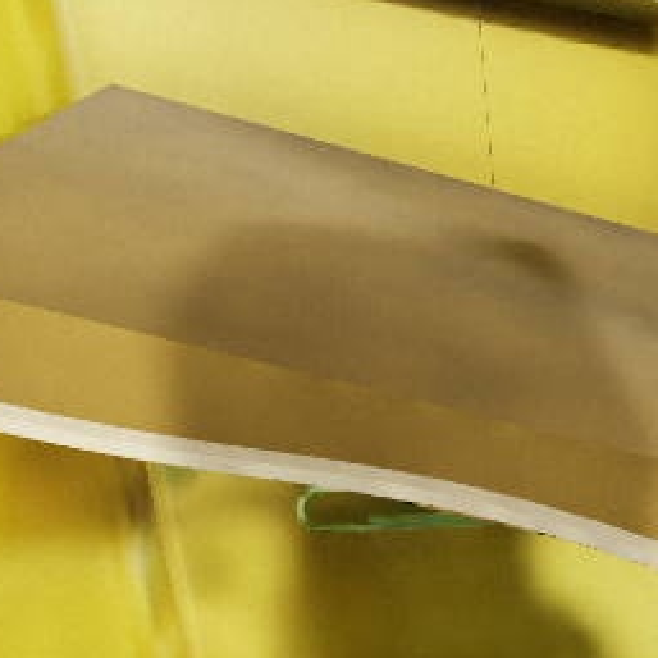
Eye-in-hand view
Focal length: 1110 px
Input: depth of the brown divider located at (139, 239)
Output: roughly 0.094 m
Input: is the green paper clip located at (316, 528) closer than 0.25 m to the camera
Output: yes
Input: how far is the green paper clip located at (316, 528) from the brown divider located at (139, 239) in real life
Output: roughly 0.089 m
Input: Find the real distance, not the image one, between the spot at (318, 300) and the spot at (244, 24).
Output: roughly 0.071 m
Input: distance camera the spot at (318, 300)
Output: roughly 0.091 m
Input: What's the camera's distance to the spot at (528, 147)?
Output: roughly 0.153 m
Input: How far is the spot at (177, 29) to the spot at (139, 551)?
Output: roughly 0.074 m
